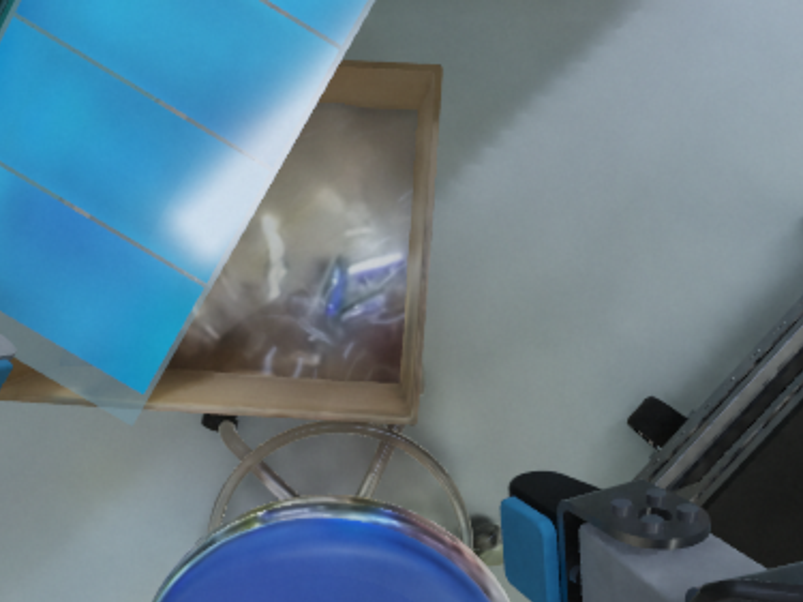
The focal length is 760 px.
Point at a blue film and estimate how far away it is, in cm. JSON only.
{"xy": [140, 296], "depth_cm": 25.3}
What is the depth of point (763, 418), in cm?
65.6
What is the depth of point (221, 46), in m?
0.24
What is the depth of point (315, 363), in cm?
81.9
